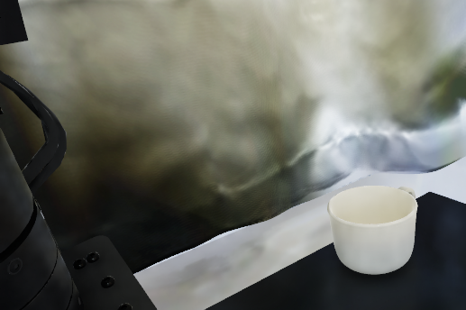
depth from camera for the cream cup at (x=376, y=232)
[metres] Just the number. 0.462
What does the cream cup at (x=376, y=232) measure across in metres? Just the number. 0.083
